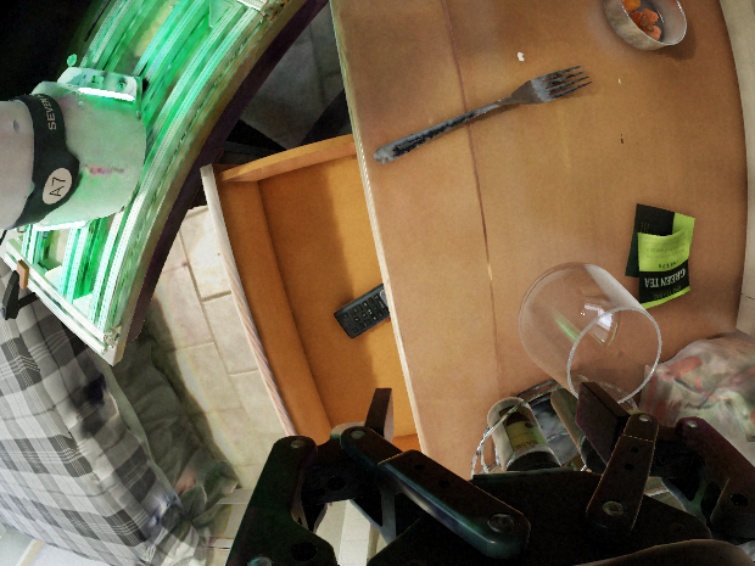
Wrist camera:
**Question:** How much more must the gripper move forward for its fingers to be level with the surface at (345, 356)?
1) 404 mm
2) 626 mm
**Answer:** 1) 404 mm

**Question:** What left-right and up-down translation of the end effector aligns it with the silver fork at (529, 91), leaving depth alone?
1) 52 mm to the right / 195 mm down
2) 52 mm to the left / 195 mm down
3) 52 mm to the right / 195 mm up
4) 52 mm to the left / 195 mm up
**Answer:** 3) 52 mm to the right / 195 mm up

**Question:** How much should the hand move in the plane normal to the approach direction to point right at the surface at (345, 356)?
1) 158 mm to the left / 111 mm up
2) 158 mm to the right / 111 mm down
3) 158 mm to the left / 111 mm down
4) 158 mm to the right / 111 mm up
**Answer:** 3) 158 mm to the left / 111 mm down

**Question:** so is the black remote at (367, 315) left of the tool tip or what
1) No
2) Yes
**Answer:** 2) Yes

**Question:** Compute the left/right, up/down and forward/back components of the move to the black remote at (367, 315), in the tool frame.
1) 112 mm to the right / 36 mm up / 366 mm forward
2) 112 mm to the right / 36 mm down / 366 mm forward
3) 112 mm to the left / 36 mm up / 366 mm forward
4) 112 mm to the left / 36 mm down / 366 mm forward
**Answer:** 4) 112 mm to the left / 36 mm down / 366 mm forward

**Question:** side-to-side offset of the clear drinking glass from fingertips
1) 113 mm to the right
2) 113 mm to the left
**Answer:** 1) 113 mm to the right

